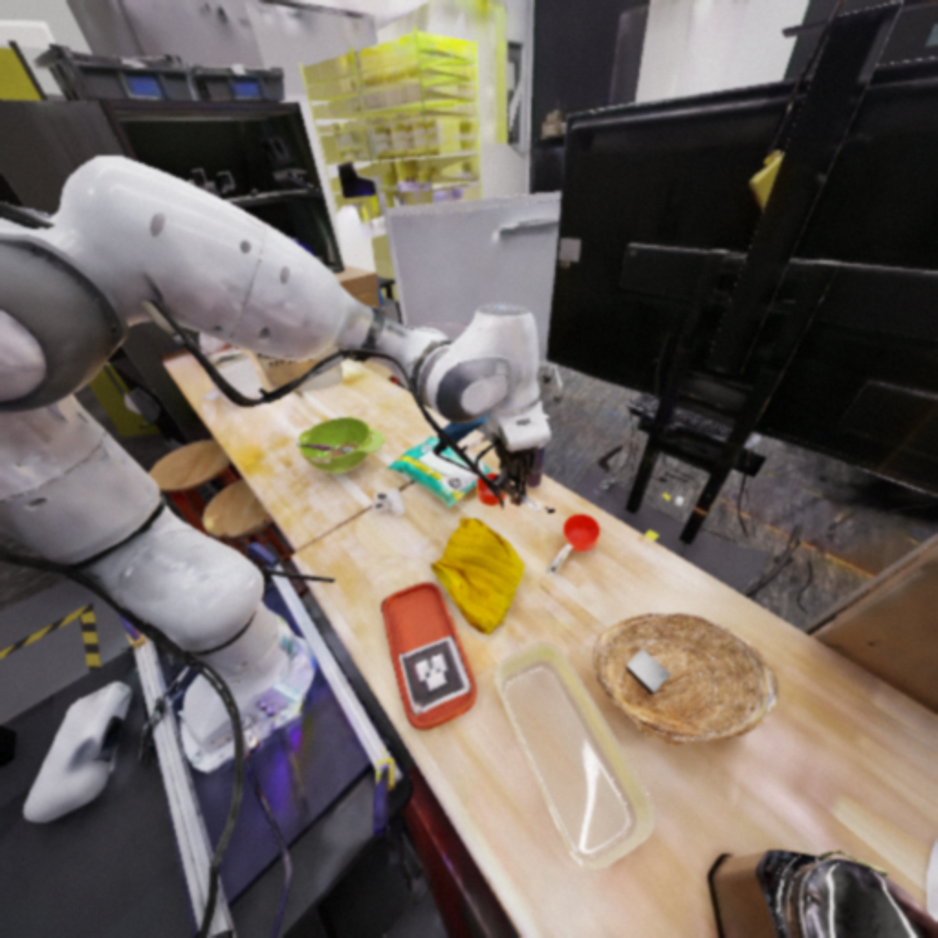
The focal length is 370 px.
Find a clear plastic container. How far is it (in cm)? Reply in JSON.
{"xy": [598, 785], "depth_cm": 49.3}
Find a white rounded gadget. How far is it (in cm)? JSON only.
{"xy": [87, 770], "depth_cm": 58.1}
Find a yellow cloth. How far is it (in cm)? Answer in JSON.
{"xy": [484, 556], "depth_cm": 70.9}
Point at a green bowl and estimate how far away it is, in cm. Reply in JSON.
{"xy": [354, 433], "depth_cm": 108.8}
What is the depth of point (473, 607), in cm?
67.1
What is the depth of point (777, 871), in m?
0.342
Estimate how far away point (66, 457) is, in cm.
31.9
